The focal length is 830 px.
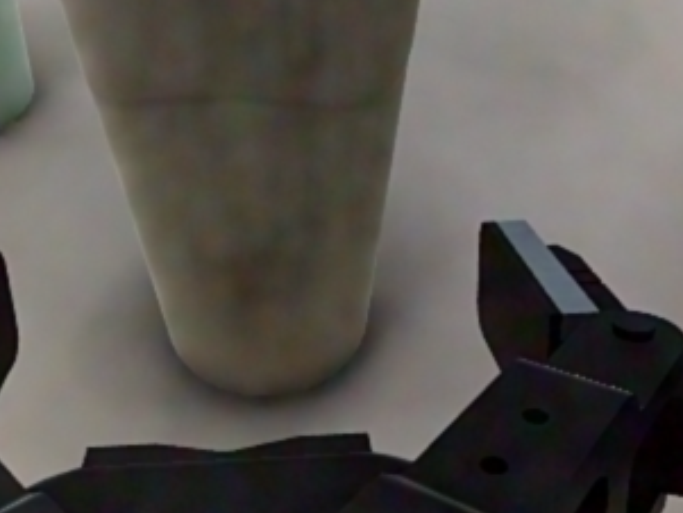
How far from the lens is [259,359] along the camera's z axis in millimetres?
234

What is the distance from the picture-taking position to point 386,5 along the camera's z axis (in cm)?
16.2

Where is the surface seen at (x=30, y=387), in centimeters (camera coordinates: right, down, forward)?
(-9.7, 4.1, 25.1)

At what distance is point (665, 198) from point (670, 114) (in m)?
0.054

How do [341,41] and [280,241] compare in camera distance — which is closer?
[341,41]

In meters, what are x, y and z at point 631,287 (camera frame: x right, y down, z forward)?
(0.094, 0.009, 0.285)

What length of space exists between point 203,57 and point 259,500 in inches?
3.81

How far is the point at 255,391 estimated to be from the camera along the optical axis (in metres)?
0.247

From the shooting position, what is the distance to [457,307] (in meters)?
0.277

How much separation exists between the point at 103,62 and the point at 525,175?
198 millimetres

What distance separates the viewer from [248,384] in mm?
244

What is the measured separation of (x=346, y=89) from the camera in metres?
0.169

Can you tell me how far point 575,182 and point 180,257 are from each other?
6.86 inches

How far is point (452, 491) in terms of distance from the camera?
0.074 metres

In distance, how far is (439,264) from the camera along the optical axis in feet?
0.952
